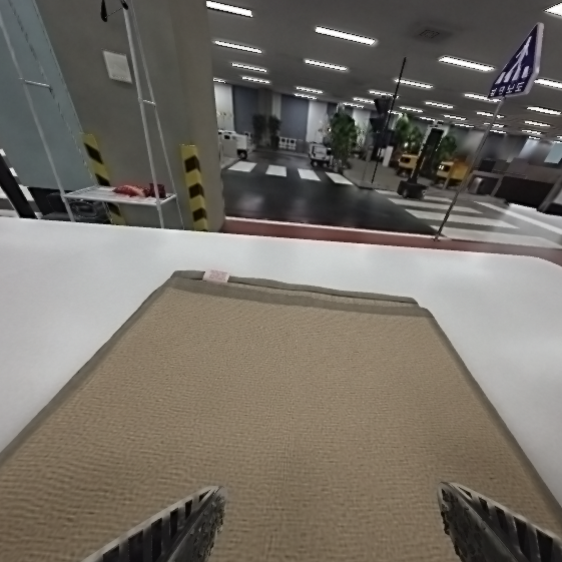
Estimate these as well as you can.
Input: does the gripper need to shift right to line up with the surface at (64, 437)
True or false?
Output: False.
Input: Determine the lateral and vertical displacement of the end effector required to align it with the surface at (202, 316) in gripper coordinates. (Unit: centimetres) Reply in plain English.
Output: To line the gripper up with the surface at (202, 316) in its own frame, it should move 11.6 cm to the left and 1.4 cm up.
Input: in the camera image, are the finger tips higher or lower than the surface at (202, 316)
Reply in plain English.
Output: In the camera image, the finger tips appear lower than the surface at (202, 316).
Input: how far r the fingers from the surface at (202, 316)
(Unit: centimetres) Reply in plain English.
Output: The straight-line distance between the gripper tips and the surface at (202, 316) is 19.9 cm.
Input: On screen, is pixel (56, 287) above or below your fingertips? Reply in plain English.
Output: In the image, pixel (56, 287) is above the fingertips.
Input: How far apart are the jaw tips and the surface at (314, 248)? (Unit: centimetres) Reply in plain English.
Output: Measured from the fingertips, the surface at (314, 248) is 37.1 cm away.
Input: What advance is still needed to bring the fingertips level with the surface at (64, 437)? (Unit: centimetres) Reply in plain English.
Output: Along the tool axis, the surface at (64, 437) sits beyond the tool tip by 6.0 cm.
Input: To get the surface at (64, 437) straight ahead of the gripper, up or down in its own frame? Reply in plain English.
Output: For pointing at the surface at (64, 437), the required vertical shift in gripper coordinates is down.
